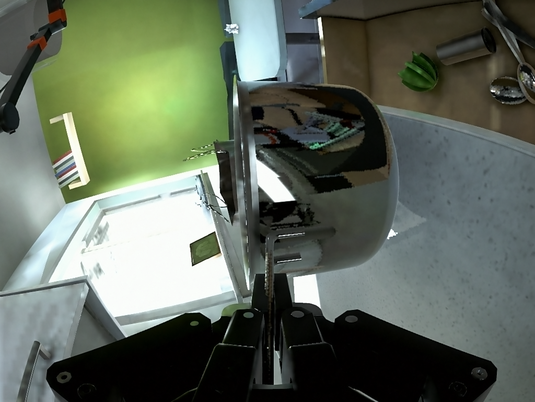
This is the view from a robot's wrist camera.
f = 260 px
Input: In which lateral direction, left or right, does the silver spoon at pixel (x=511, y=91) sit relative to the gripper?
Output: Right.
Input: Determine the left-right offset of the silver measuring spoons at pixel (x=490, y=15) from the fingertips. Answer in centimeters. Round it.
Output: 26 cm right.
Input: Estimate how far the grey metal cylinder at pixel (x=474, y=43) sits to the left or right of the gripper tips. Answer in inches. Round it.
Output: 10 in right.
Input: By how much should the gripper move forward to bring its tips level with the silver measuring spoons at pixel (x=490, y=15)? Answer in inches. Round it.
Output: 3 in.
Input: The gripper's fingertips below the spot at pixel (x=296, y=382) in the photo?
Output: No.
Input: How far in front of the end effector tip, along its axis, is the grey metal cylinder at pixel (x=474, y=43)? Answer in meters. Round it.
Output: 0.10 m.
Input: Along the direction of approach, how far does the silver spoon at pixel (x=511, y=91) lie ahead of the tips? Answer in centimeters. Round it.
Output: 8 cm.
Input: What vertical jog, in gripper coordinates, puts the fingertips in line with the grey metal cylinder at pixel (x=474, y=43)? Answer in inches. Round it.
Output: 9 in up.
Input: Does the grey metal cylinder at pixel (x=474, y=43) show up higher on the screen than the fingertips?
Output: Yes.
